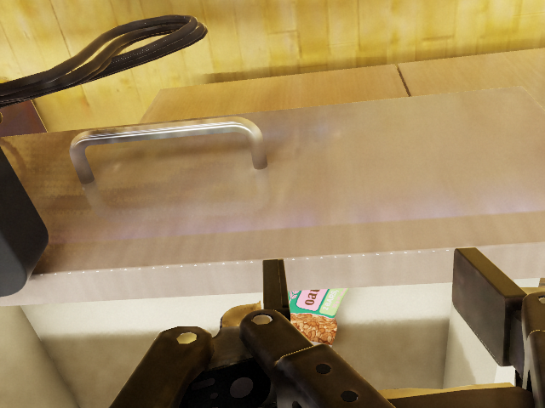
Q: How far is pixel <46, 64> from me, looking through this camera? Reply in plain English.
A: Approximately 1020 mm.
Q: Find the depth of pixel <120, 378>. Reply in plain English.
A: About 460 mm from the camera.
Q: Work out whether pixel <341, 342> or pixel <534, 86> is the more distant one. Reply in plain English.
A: Pixel <534, 86> sits farther back.
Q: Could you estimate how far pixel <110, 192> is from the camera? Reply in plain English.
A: The depth is 270 mm.
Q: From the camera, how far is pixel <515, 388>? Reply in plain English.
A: That's 98 mm.
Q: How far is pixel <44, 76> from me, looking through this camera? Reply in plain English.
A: Its depth is about 238 mm.
